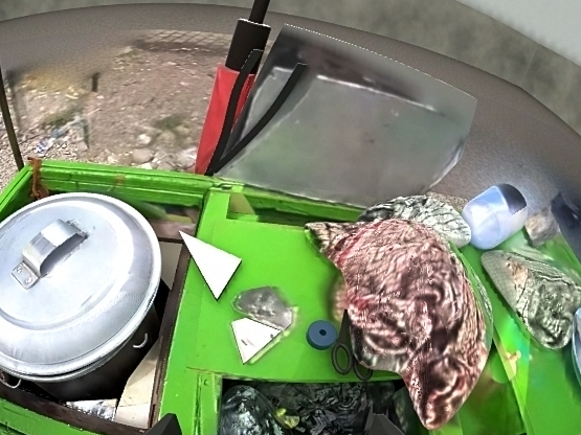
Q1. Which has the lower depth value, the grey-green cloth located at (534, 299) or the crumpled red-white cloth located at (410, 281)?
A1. crumpled red-white cloth

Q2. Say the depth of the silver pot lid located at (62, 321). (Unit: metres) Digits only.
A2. 0.253

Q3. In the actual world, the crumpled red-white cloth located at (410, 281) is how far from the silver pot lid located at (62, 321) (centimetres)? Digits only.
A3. 35.3

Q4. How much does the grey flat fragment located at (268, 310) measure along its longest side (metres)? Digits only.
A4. 0.063

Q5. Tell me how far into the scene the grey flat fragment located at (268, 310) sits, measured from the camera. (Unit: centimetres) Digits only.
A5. 33.5

